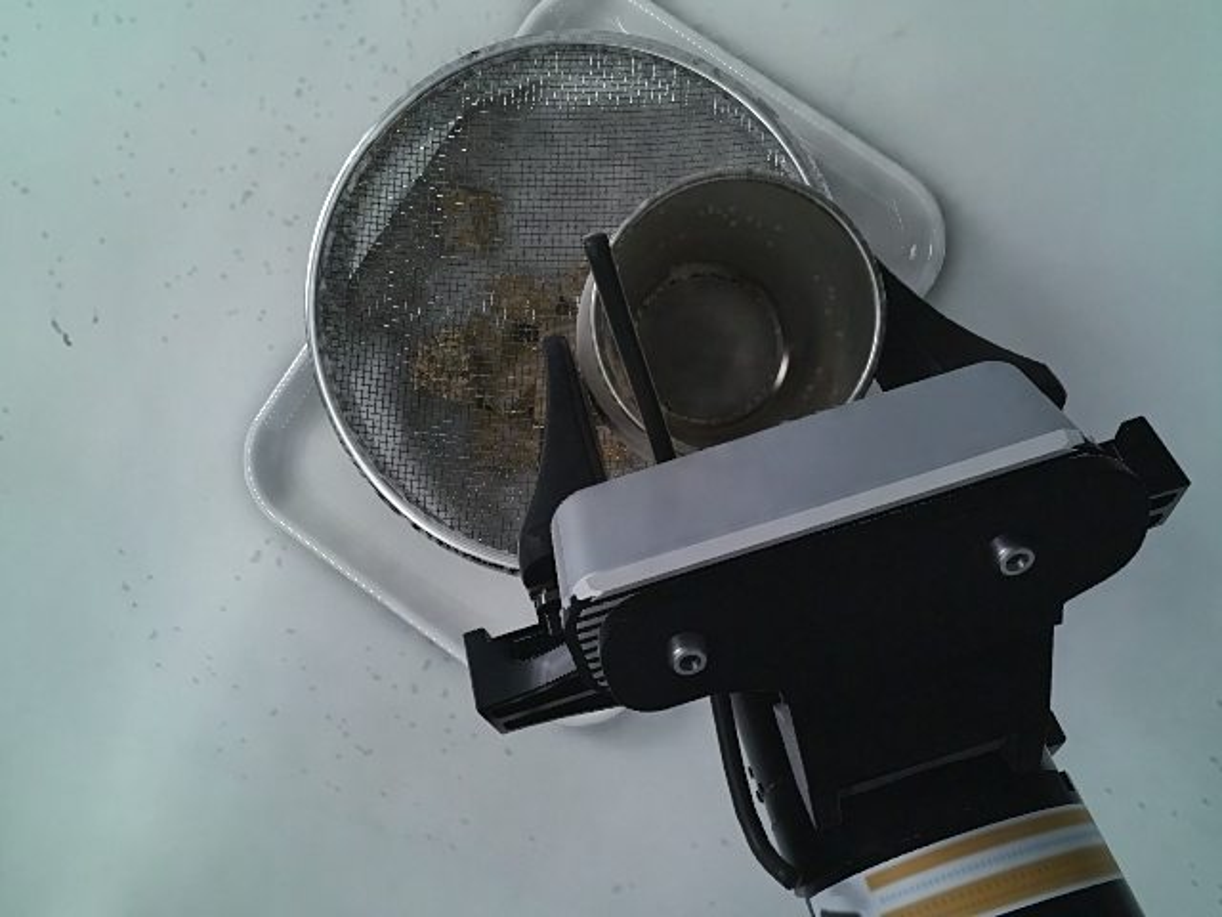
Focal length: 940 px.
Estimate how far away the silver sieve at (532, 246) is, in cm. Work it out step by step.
True size ≈ 18.7 cm
Edge pixels: (353, 462), (693, 55)
Size in pixels = √((693 − 353)² + (462 − 55)²) = 530 px
Depth = focal length × true size / size in pixels = 940 × 18.7 / 530 = 33.2 cm
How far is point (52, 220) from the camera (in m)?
0.412
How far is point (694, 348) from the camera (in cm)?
28.2
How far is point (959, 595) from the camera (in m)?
0.130
